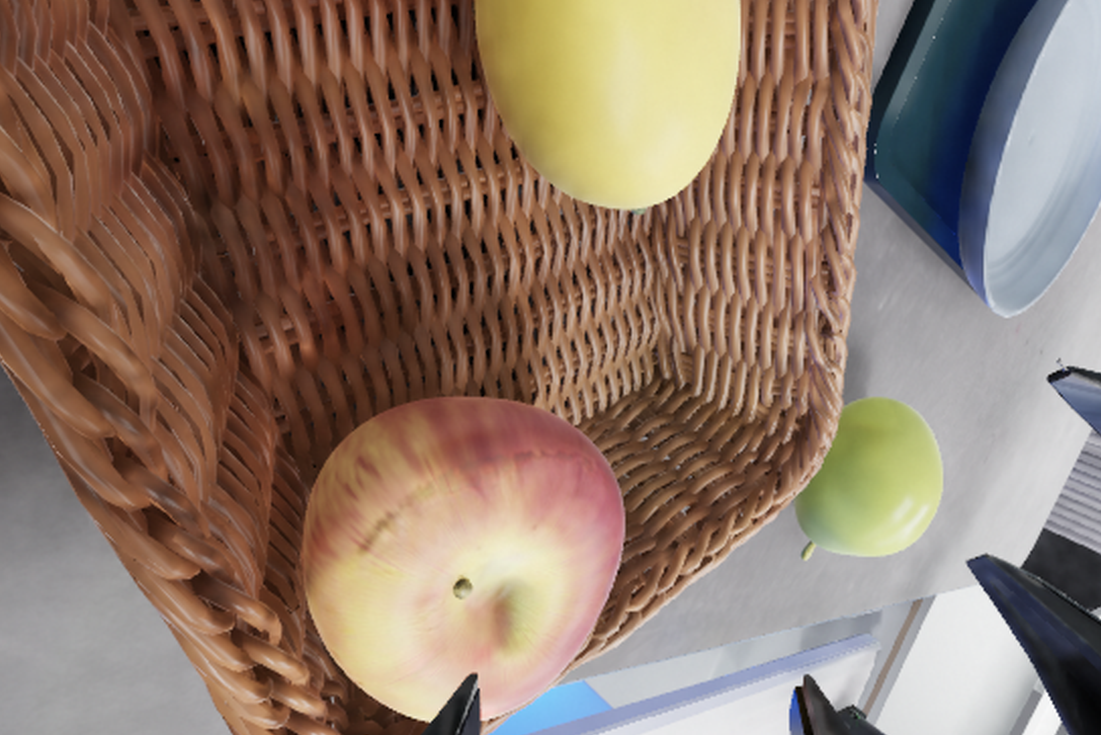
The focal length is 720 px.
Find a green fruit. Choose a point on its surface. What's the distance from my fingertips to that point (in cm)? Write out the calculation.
Where the fingertips would meet: at (642, 713), depth ≈ 11.2 cm
Green fruit: at (867, 478), depth ≈ 33.8 cm
Forward = object depth - fingertip depth = 33.8 - 11.2 = 22.6 cm
Right of the fingertips ≈ 10.4 cm
Down from the fingertips ≈ -0.8 cm
Distance = √(forward² + right² + down²) = √(22.6² + 10.4² + (-0.8)²) = 24.9 cm
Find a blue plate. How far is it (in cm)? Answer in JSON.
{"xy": [1047, 92], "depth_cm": 40.4}
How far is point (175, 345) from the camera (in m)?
0.128
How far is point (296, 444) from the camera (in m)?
0.178
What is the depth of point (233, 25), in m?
0.138
